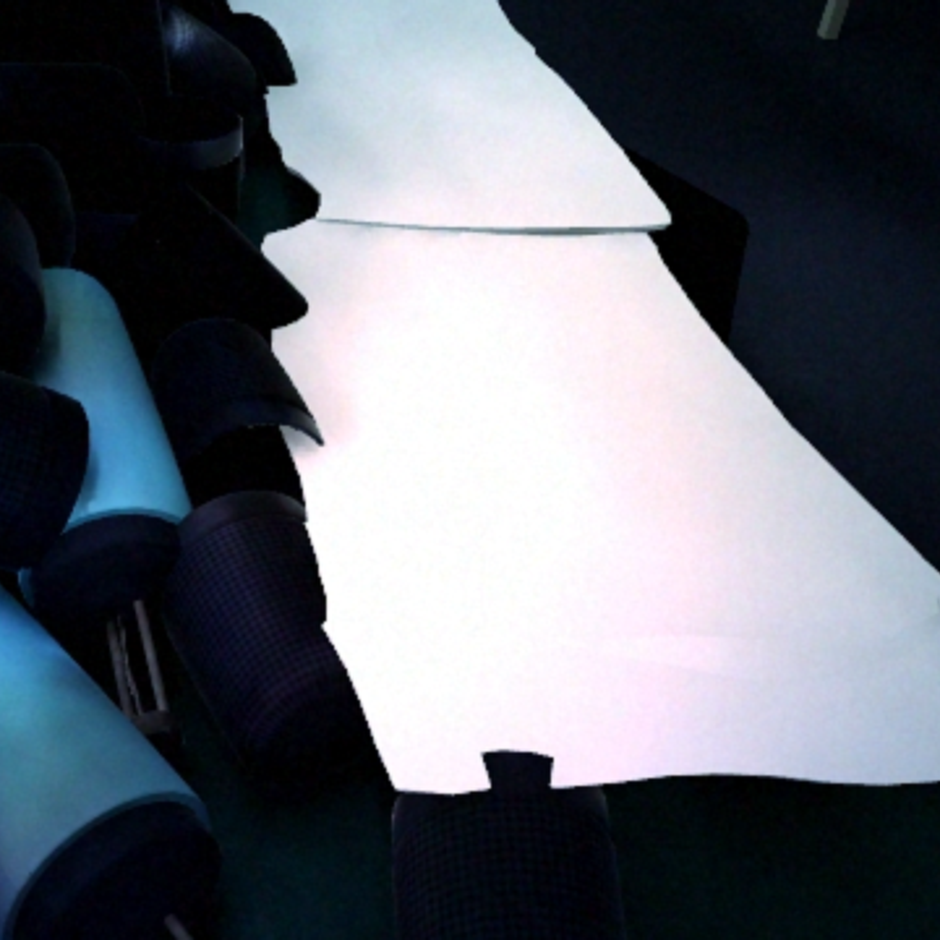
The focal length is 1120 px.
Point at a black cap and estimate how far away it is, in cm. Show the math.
Position in the image: (246, 544)
Opposite edges: (214, 499), (298, 783)
Size in pixels = √((298 − 214)² + (783 − 499)²) = 296 px
True size ≈ 5.6 cm
Distance from the camera = focal length × true size ÷ size in pixels = 1120 × 5.6 ÷ 296 = 21.2 cm
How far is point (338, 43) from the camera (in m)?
0.460
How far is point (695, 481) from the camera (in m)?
0.252
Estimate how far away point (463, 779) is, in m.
0.173
